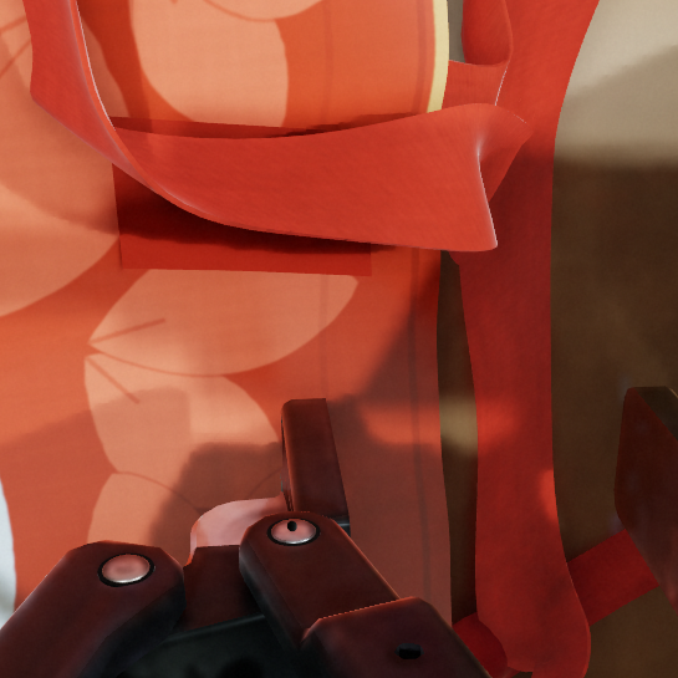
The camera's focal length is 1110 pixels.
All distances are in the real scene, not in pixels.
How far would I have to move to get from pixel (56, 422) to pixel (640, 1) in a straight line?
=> 5.1 in.
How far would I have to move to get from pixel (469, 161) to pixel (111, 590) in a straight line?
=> 3.4 in.
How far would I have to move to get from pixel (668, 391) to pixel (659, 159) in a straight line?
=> 2.6 in.
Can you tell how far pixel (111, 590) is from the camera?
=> 4.4 in.
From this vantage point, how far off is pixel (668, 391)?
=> 6.5 in.
